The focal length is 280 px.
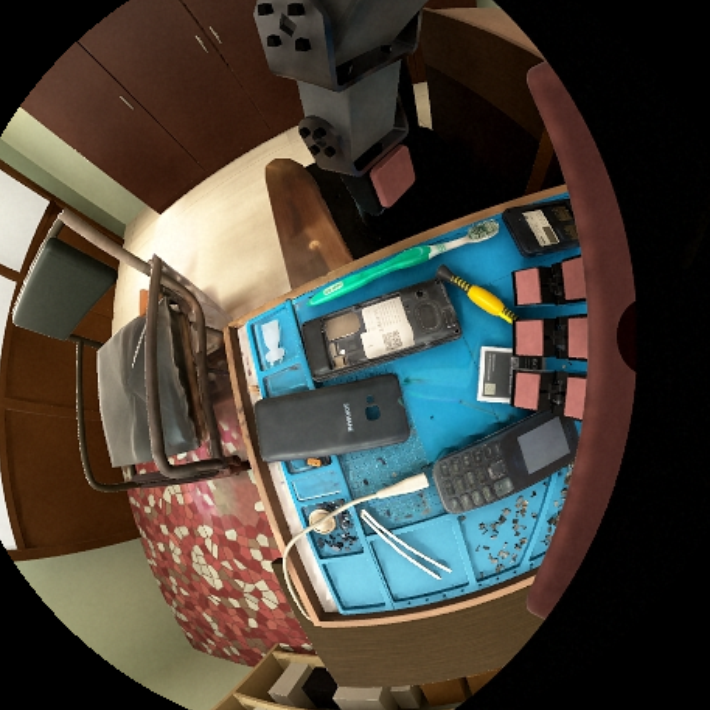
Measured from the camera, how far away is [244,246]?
129.1cm

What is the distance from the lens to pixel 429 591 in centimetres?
17.0

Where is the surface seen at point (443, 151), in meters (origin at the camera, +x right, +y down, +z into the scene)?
(0.265, -0.594, 0.638)

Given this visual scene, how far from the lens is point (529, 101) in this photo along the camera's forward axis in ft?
1.057

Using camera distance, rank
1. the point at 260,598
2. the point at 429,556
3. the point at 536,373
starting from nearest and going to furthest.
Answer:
1. the point at 536,373
2. the point at 429,556
3. the point at 260,598

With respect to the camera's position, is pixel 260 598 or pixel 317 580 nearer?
pixel 317 580

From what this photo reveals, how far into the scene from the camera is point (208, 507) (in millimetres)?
1071

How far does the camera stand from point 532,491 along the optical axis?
0.168m

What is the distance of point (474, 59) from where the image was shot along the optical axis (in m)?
0.350

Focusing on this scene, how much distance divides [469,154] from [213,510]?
1.781 m

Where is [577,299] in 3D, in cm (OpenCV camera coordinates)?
(13.2, -3.1, 12.6)

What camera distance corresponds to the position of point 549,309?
0.189 m

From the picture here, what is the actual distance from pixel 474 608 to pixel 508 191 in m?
0.975

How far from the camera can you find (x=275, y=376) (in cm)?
24.0

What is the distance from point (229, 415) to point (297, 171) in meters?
1.069

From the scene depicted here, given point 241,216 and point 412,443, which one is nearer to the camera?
point 412,443

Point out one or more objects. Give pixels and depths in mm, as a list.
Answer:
- black phone back cover [342,415]: 209 mm
- white cable [406,485]: 184 mm
- toothbrush [423,250]: 214 mm
- screwdriver [443,272]: 204 mm
- dark grey keypad phone [533,445]: 162 mm
- opened black phone [401,317]: 214 mm

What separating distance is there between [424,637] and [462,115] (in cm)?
127.7
